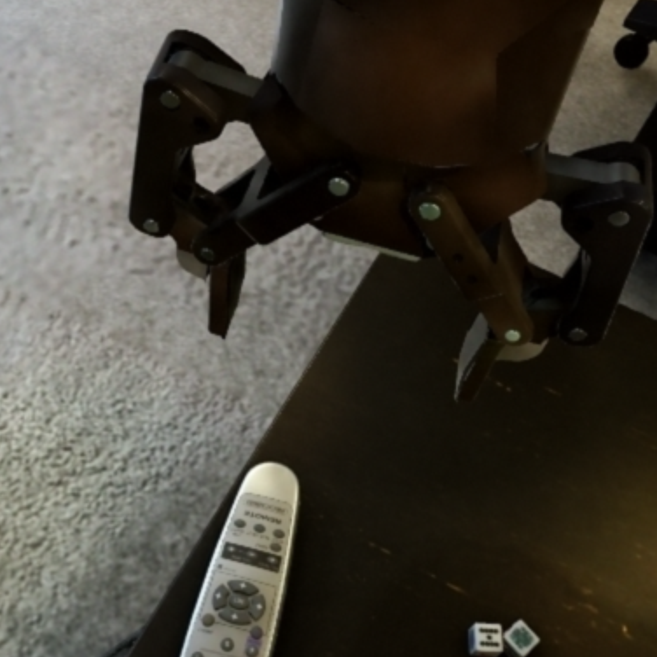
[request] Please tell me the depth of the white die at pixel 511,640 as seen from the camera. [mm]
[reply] 482
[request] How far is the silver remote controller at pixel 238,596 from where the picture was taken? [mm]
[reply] 473
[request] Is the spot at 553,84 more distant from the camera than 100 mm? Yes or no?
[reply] yes
